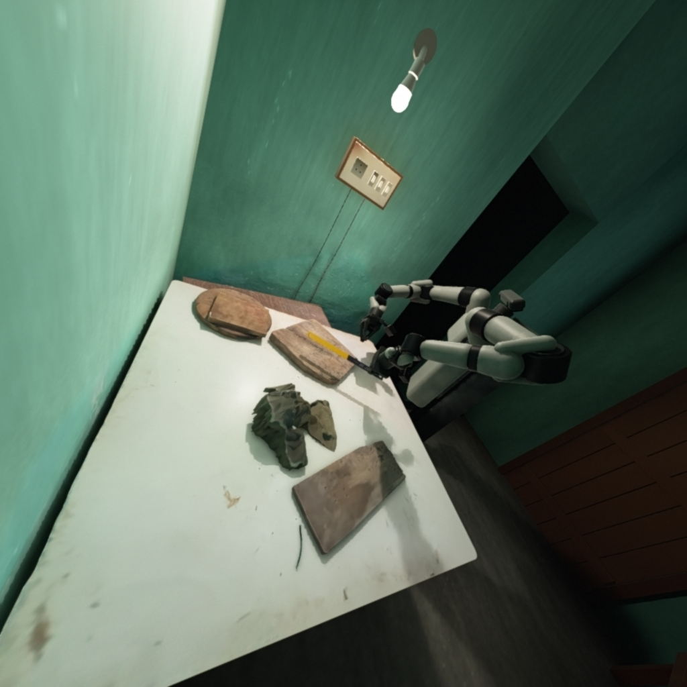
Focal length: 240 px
Q1. Please determine whether pixel [306, 487] is closer to the camera than the rectangular wooden block at [245, 315].
A1. Yes

Q2. For this photo, is the olive green cloth at [274, 423] or pixel [481, 147] closer to the camera?
A2. The olive green cloth at [274, 423]

Q3. Check which of pixel [420, 288] and the grey brown wooden plank at [325, 496] is farther from the camera.
A3. Pixel [420, 288]

Q4. From this vantage point, how far off is pixel [461, 159]?
A4. 1034 mm

Q5. How far is pixel [496, 35] from me, looking through this camera?
A5. 805 mm

Q6. Depth estimate for pixel [13, 405], please.
A6. 237 mm

Q7. depth from camera for pixel [610, 100]
A7. 1019 mm

